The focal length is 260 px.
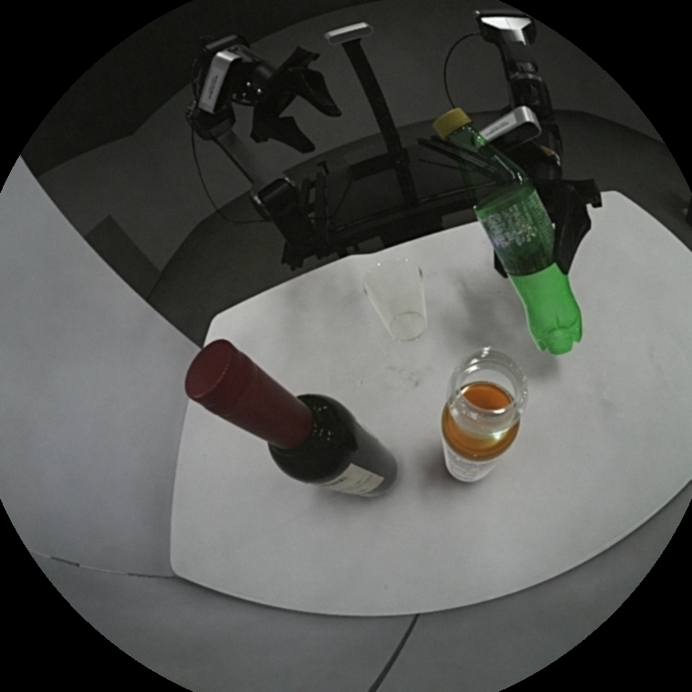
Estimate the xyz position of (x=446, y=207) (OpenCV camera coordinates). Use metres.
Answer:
(0.228, -0.315, 0.505)

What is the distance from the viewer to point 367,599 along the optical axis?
180 millimetres

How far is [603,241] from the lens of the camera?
296 mm

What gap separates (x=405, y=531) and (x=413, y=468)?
71mm

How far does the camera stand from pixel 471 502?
209mm

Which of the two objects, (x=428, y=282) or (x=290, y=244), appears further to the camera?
(x=290, y=244)

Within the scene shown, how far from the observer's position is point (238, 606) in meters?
0.187

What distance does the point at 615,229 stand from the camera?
0.961ft

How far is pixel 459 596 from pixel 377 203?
0.832 metres

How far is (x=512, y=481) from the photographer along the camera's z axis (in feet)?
0.665

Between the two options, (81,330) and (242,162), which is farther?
(242,162)

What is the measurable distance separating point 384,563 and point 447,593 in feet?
0.248

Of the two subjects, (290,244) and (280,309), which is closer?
(280,309)

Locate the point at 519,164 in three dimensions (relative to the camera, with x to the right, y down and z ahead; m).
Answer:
(0.190, -0.198, 0.191)

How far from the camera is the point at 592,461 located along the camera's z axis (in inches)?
6.61

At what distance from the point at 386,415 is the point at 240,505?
243 mm

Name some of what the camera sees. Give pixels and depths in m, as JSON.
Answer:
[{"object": "green soda bottle", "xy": [487, 187], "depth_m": 0.150}, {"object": "transparent cup", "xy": [386, 286], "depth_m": 0.345}, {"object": "wine bottle", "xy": [323, 436], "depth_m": 0.139}, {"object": "orange juice bottle", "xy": [475, 443], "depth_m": 0.124}]

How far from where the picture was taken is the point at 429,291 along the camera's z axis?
391 millimetres
